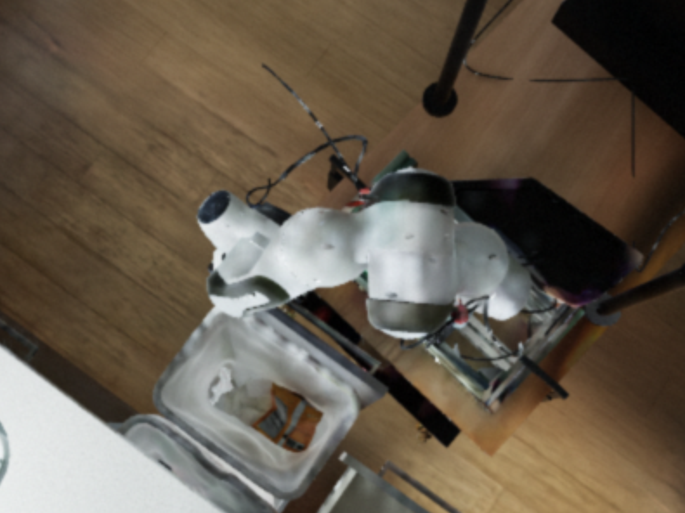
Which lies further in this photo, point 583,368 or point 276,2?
point 276,2

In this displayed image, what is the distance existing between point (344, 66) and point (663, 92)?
3.693ft

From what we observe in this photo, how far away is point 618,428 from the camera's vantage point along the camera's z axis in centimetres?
253.2

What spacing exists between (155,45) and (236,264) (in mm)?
1496

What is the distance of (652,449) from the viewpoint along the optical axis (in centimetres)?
252.4

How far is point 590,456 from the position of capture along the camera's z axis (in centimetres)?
251.3

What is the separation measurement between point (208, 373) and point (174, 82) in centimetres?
98.8

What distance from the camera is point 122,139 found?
8.649 feet

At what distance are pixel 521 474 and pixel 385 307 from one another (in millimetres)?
1567

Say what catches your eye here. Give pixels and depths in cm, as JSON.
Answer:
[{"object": "crumpled packet", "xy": [299, 422], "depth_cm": 207.0}]

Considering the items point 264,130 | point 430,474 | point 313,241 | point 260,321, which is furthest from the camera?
point 264,130

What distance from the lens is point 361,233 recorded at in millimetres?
1131

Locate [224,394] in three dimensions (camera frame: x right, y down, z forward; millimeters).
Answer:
(-307, 358, 2294)

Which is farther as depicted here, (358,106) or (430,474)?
(358,106)

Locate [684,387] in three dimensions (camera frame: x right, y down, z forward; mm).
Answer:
(992, 380, 2563)

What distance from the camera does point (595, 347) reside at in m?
2.58

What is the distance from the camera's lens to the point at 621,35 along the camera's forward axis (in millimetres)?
1857

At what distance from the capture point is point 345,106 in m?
2.69
